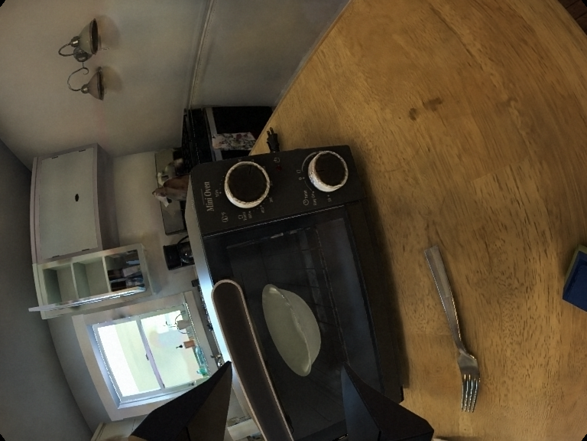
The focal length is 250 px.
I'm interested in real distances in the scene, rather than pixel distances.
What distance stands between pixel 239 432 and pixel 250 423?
4.18 inches

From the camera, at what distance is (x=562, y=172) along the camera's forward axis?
10.7cm

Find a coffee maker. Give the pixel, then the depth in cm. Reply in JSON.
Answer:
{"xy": [173, 253], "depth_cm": 166.9}

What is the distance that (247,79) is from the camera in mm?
1582

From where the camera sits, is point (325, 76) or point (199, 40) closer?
point (325, 76)

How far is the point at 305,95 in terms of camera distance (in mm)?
380

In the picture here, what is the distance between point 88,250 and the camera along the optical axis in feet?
4.495

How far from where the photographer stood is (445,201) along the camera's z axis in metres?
0.215

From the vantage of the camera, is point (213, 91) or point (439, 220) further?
point (213, 91)

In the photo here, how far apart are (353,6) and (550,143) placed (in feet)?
0.933

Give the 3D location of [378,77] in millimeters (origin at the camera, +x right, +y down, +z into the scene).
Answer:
(100, -167, 248)

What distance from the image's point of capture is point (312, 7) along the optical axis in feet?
3.490

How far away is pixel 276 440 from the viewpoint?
175 millimetres

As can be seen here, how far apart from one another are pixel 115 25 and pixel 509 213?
157.1cm

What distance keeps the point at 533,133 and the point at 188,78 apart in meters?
1.769

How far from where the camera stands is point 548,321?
12.2 cm

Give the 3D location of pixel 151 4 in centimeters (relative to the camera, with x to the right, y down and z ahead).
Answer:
(-68.7, -104.2, 74.7)

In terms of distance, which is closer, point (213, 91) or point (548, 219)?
point (548, 219)

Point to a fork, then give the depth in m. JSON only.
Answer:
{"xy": [434, 262], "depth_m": 0.233}
